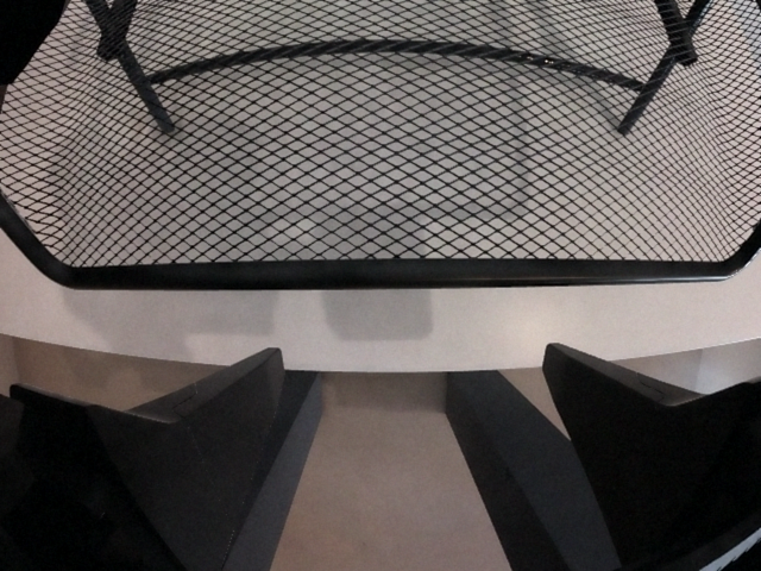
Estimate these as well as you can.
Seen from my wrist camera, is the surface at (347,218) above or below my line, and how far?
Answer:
Up: 3.5 cm
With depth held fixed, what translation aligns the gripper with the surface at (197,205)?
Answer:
Left: 11.8 cm; up: 4.6 cm
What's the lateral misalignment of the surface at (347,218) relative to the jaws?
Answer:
Left: 3.0 cm
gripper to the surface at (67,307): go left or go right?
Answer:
Left
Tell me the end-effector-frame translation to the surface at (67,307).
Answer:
Left: 24.3 cm; down: 1.4 cm; forward: 7.0 cm
